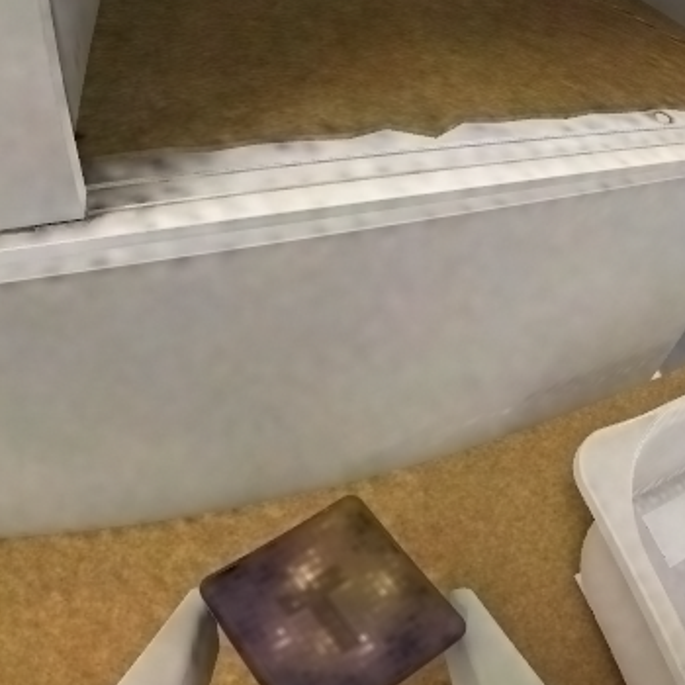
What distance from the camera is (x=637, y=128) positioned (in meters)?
0.27

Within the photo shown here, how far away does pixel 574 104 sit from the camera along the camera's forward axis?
273mm

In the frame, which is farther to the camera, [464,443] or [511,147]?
[464,443]

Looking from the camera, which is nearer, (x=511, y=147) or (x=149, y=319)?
(x=149, y=319)

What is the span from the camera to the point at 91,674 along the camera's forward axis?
299mm

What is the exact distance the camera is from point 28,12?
0.13 meters

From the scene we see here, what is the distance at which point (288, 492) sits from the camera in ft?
1.25

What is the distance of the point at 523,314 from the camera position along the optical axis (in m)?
0.30

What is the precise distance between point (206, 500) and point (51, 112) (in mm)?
263

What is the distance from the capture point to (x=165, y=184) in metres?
0.21

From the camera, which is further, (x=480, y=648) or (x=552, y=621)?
(x=552, y=621)

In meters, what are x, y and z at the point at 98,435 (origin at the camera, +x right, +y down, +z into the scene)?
(-0.117, 0.049, 0.271)

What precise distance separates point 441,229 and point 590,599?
0.27 metres

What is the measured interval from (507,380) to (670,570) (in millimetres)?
190

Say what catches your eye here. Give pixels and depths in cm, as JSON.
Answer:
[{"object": "dark purple die", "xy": [284, 617], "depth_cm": 9.9}]

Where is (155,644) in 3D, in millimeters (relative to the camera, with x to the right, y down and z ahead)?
(-32, 56, 94)

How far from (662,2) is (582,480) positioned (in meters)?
0.42

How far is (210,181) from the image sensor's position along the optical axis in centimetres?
21.5
